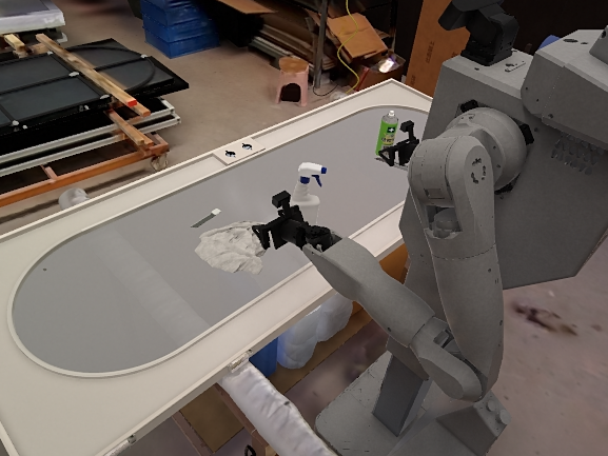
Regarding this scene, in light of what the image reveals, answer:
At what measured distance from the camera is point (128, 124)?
2.840 m

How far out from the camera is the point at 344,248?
43.58 inches

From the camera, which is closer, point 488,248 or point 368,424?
point 488,248

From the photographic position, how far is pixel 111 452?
976 millimetres

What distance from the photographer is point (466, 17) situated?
2.764 ft

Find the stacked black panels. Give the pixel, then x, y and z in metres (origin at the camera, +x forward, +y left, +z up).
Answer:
[74, 112], at (2.725, 1.274, 0.645)

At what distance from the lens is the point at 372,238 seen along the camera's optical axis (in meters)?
1.520

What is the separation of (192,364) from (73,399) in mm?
256

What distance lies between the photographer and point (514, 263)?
0.950 meters

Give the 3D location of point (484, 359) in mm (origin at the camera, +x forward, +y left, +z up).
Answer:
(881, -336, -245)

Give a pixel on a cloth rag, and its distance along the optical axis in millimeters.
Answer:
[237, 241], 1421 millimeters

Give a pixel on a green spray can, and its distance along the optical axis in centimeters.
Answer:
(388, 132), 179.3 centimeters

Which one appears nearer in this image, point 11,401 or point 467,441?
point 11,401

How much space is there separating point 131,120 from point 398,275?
186.1 centimetres

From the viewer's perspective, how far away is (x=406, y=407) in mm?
1541

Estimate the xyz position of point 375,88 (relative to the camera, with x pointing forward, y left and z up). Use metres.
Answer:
(2.304, -0.348, 0.674)

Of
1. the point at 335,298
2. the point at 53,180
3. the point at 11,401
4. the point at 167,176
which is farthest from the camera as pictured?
the point at 53,180

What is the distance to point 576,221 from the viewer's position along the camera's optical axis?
815 millimetres

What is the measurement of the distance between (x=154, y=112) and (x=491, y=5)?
8.315ft

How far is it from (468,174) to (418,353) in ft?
1.342

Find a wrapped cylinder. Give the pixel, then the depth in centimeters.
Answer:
[283,419], 108.0 centimeters
